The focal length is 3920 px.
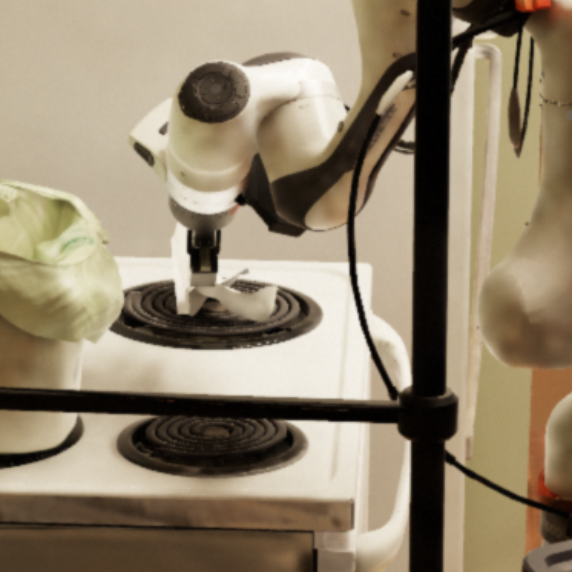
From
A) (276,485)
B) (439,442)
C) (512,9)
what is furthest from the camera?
(276,485)

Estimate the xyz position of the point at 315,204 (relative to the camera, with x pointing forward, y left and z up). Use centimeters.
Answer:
(386.2, -2.9, 8.0)

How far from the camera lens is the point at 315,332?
4255 millimetres

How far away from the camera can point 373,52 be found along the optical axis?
3.761 m

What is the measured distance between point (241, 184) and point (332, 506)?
0.386 metres

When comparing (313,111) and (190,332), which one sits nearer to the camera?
(313,111)

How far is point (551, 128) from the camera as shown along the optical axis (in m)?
3.583

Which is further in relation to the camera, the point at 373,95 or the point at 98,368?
the point at 98,368

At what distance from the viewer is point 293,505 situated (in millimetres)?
3763

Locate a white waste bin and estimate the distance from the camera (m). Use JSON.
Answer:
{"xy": [26, 279], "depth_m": 3.753}

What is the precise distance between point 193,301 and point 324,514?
0.549m

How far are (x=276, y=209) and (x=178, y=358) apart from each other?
0.332 meters

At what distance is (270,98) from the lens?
3876 mm

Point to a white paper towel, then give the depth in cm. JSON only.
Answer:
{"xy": [239, 302], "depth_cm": 423.2}

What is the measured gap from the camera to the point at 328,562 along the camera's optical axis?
3.778 m

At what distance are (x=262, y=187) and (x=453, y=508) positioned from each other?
90.9cm

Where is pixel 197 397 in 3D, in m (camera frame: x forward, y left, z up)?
(3.342, 0.076, -0.095)

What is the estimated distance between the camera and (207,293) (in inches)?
167.28

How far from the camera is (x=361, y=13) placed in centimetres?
376.1
